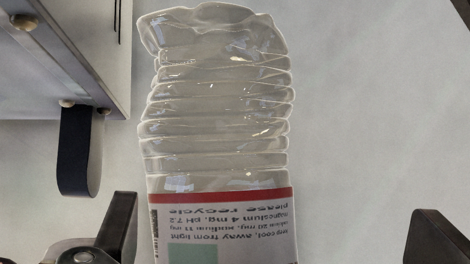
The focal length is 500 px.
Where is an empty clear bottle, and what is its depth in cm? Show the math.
Pixel: (198, 153)
Edges: (144, 170), (283, 167)
Span in the image = √((283 - 144)² + (170 - 167)²) = 139 px
Real span ≈ 6.8 cm
Depth = focal length · real span / span in the image = 500 · 6.8 / 139 = 24.5 cm
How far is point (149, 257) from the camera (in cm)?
27.4
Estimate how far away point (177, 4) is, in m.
0.293
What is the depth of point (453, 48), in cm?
28.8
